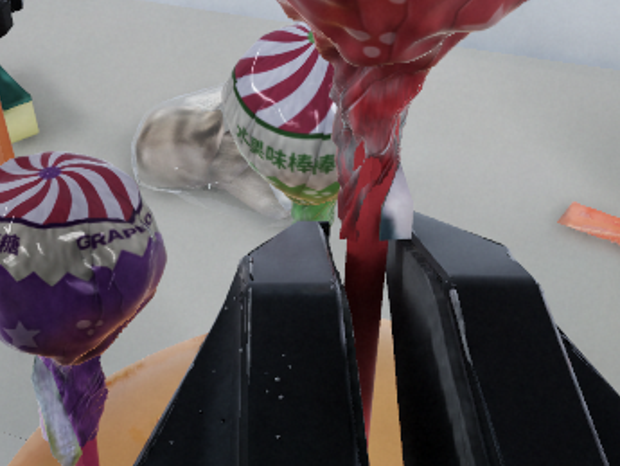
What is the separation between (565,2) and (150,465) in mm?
667

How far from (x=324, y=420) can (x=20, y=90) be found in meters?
0.624

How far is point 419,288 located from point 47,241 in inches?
2.29

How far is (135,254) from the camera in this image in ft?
0.423

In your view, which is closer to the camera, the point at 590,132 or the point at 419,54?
the point at 419,54

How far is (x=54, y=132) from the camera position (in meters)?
0.666

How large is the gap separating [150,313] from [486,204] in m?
0.205

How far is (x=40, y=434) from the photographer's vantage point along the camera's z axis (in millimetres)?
212

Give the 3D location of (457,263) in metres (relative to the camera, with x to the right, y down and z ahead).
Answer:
(0.012, 0.002, 0.080)

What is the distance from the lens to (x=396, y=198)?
0.089 m

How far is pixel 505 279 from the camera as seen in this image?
0.076 meters

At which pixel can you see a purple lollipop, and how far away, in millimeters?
(87, 225), 125 millimeters

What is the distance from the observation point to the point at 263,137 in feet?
0.473

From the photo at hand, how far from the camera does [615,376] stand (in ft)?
1.605

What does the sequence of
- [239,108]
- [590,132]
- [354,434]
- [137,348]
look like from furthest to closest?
[590,132]
[137,348]
[239,108]
[354,434]

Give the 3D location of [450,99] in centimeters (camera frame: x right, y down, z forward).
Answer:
(9.4, -8.9, 67.8)

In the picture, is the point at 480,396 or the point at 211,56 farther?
the point at 211,56

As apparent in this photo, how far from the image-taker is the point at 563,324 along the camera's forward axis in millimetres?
516
